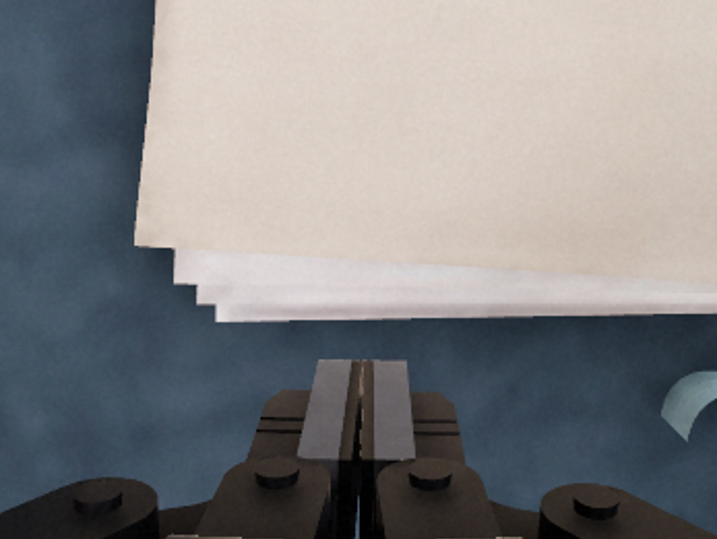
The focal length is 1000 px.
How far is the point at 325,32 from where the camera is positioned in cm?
19.1

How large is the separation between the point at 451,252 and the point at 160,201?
0.186ft

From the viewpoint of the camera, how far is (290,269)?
7.99 inches

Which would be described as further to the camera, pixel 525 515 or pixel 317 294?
pixel 317 294

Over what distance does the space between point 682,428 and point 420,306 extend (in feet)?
0.19

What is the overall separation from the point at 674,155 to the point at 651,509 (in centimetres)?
10.2

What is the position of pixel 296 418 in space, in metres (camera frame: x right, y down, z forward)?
(-0.009, 0.021, 0.141)

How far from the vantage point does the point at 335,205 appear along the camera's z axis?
195 mm

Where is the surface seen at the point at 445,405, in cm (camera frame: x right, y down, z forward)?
(1.3, 2.0, 14.6)

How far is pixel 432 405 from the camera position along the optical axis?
0.15 meters

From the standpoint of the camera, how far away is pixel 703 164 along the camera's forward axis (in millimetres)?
191

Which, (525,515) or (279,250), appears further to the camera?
(279,250)

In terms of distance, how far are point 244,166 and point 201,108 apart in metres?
0.01

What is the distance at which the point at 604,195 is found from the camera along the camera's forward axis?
0.630 ft

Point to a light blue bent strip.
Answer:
(703, 391)

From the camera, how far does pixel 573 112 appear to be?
19.1 centimetres

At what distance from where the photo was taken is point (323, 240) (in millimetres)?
195
